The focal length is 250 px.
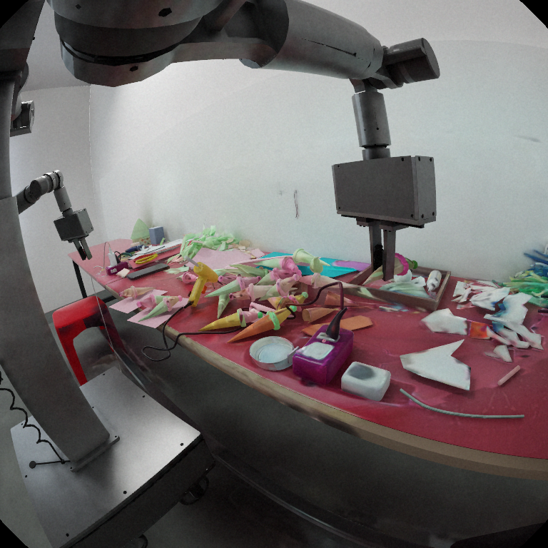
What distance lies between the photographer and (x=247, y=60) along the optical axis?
151mm

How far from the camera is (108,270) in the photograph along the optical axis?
0.911 meters

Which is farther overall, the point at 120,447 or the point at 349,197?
the point at 120,447

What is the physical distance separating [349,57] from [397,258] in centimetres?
29.9

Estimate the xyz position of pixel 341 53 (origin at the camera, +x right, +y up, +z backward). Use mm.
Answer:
(56, 183, -149)

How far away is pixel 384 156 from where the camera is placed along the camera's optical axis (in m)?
0.293

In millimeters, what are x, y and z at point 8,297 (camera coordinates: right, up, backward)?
(-510, -46, -292)

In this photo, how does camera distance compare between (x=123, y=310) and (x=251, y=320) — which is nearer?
(x=251, y=320)

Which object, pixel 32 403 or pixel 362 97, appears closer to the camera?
pixel 362 97

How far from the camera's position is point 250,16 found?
4.60 inches

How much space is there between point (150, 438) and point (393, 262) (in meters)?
0.694

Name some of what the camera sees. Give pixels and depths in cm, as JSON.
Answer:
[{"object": "white rounded block", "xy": [358, 377], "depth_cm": 28.2}, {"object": "red stool", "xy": [88, 308], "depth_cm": 121.1}, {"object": "brown tray", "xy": [379, 296], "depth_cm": 51.6}]

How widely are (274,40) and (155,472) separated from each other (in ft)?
2.439

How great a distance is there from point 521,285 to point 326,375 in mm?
601

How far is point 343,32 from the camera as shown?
0.134m

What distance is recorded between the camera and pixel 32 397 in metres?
0.319

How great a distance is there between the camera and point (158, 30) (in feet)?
0.207

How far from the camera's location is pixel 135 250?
1262mm
